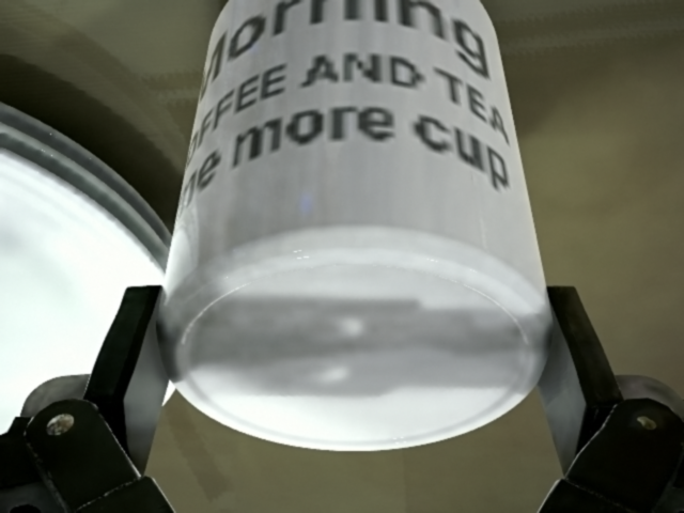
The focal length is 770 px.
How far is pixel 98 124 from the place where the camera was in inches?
10.03

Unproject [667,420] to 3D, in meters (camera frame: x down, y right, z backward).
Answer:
(0.026, 0.052, -0.122)

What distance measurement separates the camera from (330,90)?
152 millimetres

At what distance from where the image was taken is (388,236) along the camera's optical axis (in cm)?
12.9

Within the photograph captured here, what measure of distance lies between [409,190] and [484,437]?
315 mm

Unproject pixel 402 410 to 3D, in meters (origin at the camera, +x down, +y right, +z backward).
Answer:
(0.035, 0.014, -0.175)

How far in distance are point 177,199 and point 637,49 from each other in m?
0.165

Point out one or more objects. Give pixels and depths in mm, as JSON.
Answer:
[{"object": "white mug", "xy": [336, 296], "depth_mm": 140}]

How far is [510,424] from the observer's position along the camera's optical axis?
413 mm

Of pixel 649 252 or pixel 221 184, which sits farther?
pixel 649 252

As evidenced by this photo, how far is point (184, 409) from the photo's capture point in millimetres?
388

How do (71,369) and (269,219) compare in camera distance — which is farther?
(71,369)

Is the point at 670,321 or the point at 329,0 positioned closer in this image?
the point at 329,0

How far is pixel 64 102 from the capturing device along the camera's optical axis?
248 millimetres

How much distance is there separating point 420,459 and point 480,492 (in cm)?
6.1

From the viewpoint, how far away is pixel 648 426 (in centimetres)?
12.0

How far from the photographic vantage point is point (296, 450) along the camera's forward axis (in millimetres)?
424

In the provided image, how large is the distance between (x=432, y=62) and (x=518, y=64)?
3.65 inches
